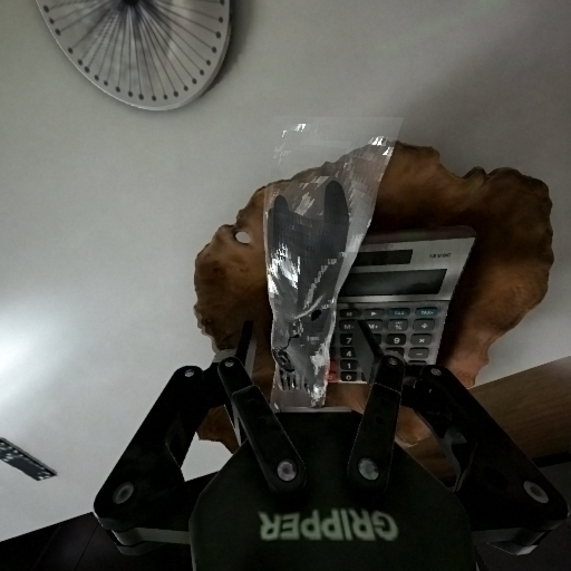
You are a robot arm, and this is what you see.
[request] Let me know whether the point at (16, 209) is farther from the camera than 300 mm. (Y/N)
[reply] N
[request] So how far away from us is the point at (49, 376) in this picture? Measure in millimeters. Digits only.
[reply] 253
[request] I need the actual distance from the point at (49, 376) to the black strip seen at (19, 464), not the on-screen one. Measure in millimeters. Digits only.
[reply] 180
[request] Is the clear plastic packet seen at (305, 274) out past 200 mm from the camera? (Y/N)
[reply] N
